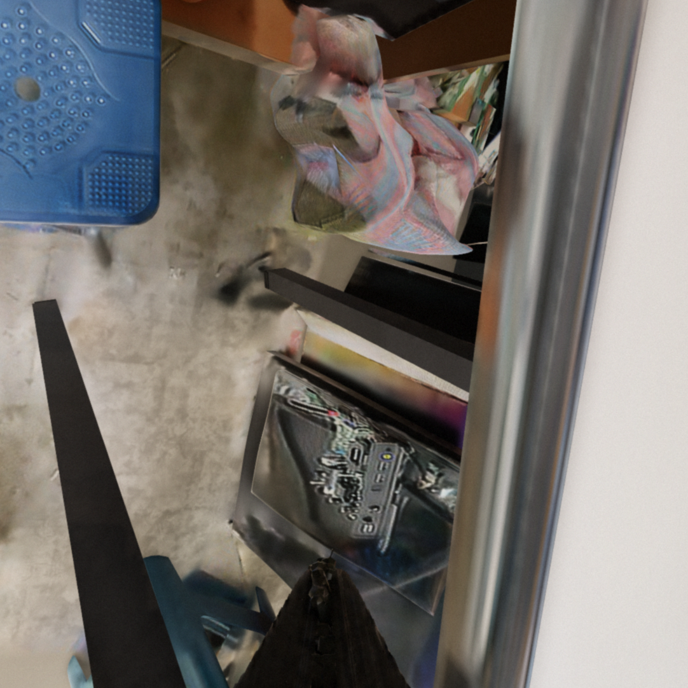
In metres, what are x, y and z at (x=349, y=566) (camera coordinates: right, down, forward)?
(0.010, 0.420, 1.148)

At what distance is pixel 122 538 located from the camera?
42.1 cm

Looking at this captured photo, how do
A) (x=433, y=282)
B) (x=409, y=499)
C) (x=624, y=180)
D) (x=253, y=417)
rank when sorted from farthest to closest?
(x=253, y=417) > (x=433, y=282) > (x=409, y=499) > (x=624, y=180)

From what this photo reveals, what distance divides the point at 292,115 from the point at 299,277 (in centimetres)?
31.3

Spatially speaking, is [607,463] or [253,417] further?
[253,417]

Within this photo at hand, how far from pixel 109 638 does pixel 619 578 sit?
0.311 metres

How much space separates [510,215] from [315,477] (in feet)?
3.609

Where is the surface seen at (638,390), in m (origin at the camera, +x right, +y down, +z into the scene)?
(0.049, 0.008, 0.102)

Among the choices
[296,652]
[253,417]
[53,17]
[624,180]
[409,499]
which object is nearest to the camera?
[296,652]

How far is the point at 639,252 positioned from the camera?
93 millimetres

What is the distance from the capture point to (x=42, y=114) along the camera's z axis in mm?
637

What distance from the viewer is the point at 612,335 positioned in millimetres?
95

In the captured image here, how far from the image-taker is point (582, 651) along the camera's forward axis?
0.379 ft

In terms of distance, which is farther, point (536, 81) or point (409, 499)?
point (409, 499)

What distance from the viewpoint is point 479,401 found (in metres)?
0.098

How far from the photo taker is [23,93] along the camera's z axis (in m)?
0.624

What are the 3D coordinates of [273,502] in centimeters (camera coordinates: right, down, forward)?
(-14.5, 32.3, 123.3)

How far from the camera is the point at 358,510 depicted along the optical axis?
1085 millimetres

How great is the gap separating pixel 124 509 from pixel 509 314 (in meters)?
0.432

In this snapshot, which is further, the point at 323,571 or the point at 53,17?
the point at 53,17

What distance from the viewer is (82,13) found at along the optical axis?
63.0 centimetres

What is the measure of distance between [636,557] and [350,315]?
880 millimetres

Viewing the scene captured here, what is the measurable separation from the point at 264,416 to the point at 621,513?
1.273 m
